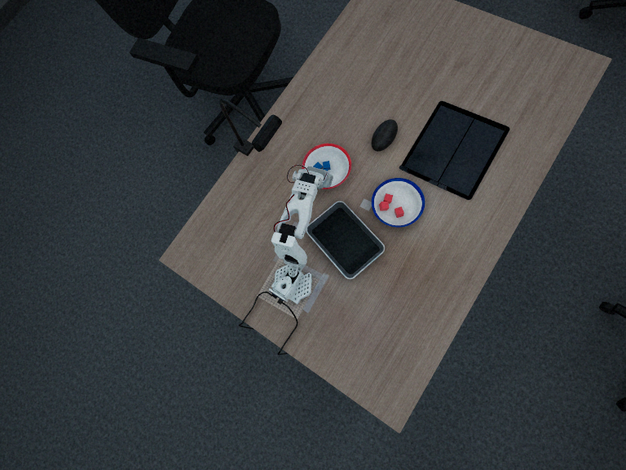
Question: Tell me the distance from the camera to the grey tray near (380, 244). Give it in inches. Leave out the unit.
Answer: 40.6

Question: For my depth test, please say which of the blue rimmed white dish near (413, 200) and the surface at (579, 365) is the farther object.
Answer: surface at (579, 365)

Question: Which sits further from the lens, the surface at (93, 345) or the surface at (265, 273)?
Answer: surface at (93, 345)

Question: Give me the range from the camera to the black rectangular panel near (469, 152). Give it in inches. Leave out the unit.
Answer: 42.6

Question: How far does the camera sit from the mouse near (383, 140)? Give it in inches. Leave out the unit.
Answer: 43.4

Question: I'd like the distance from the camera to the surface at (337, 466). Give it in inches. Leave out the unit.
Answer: 61.9

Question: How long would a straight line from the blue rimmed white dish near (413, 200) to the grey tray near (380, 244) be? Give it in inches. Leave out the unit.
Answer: 6.2

